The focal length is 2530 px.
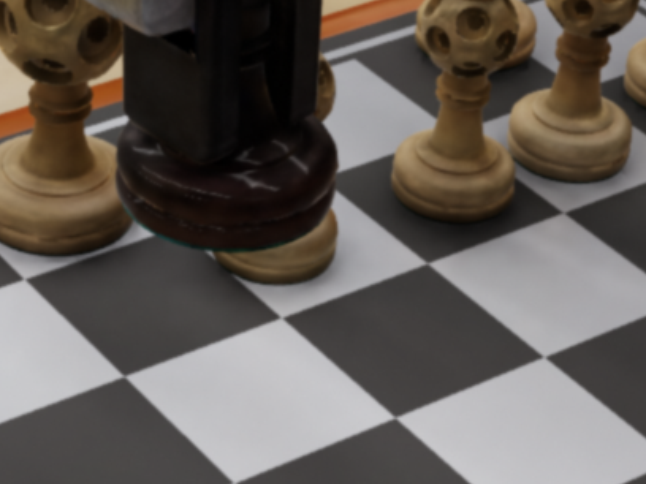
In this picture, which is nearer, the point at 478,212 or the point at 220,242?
the point at 220,242

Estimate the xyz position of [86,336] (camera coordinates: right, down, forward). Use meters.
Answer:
(-0.049, 0.020, 0.527)

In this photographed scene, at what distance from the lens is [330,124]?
0.603 metres

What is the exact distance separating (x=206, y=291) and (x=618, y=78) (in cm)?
14.1

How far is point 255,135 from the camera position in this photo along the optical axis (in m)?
0.409

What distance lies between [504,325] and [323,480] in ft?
0.220

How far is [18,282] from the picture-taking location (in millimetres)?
541

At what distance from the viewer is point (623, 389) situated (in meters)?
0.526

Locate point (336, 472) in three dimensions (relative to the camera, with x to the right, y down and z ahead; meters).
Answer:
(0.003, 0.045, 0.497)

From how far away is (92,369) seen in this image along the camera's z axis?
0.518 meters

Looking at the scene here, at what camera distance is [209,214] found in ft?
1.324

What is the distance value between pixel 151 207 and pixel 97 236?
0.467 ft

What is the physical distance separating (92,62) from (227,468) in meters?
0.094

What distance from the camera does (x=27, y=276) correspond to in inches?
21.38

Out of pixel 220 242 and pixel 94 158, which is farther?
pixel 94 158

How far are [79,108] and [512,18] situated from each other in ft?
0.314

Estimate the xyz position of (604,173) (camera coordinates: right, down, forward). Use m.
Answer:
(0.065, -0.016, 0.590)

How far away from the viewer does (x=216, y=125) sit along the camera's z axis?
400 mm

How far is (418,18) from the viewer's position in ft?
2.072
